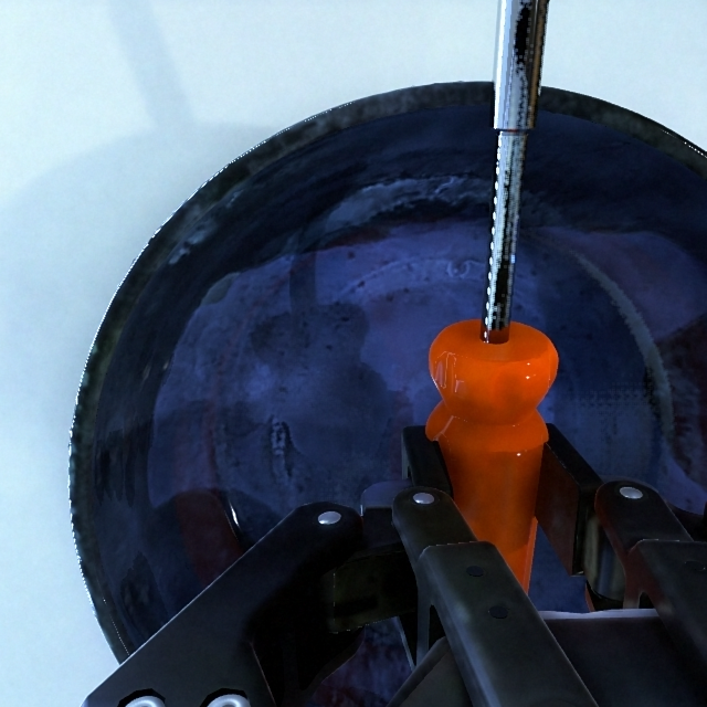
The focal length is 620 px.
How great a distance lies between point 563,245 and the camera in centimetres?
18.5

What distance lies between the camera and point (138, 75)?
19.7cm

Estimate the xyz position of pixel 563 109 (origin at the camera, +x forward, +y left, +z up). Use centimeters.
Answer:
(13.6, -4.6, 5.3)

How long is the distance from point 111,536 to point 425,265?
0.11m

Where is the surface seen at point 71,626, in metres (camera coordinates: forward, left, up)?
(0.214, 0.097, -0.094)

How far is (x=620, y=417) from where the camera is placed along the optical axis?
0.20m

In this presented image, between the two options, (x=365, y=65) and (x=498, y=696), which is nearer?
(x=498, y=696)

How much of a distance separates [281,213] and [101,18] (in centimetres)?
9.8

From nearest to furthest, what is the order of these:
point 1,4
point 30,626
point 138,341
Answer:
point 138,341 → point 1,4 → point 30,626

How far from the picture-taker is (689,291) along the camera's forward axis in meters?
0.17

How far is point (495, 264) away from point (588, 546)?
62 millimetres

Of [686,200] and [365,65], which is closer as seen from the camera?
[686,200]

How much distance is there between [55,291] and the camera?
0.20 metres

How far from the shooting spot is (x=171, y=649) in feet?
0.27

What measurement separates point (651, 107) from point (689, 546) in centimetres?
16.0

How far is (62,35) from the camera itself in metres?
0.20

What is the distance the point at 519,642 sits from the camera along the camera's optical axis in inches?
3.00
